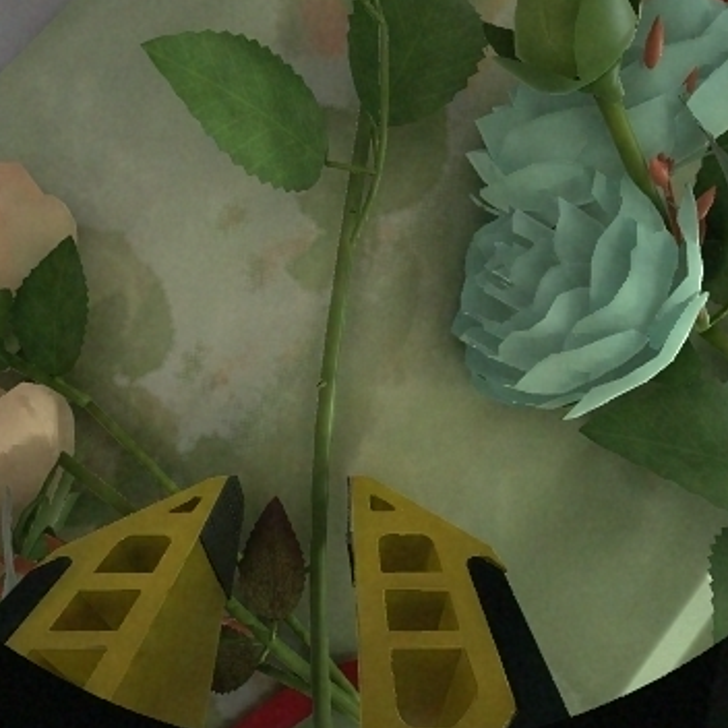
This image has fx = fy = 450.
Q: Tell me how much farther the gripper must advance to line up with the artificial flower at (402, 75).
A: 8.1 centimeters
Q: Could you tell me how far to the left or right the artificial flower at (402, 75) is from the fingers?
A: 2.8 centimeters right
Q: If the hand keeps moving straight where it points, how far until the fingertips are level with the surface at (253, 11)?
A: 13.8 centimeters
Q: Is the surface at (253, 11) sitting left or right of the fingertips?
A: left
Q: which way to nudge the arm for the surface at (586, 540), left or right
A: right
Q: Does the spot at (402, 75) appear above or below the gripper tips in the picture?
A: above
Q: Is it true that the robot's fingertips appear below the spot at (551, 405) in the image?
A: yes
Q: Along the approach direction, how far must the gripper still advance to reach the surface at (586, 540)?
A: 0.8 centimeters
